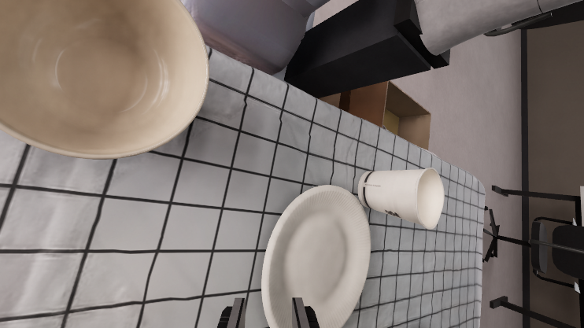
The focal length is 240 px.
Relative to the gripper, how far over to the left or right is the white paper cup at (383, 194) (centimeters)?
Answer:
Right by 14.6cm.
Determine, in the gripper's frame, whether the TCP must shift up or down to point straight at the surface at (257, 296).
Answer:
Down.
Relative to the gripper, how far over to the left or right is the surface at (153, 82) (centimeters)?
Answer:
Left by 9.0cm.
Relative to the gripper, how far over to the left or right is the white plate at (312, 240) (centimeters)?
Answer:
Right by 5.0cm.
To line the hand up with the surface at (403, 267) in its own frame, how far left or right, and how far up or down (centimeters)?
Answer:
Right by 22.5cm, down by 8.0cm.
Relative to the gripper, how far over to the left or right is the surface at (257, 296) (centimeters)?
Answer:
Left by 1.1cm.
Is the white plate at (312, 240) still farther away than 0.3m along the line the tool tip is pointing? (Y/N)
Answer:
N.
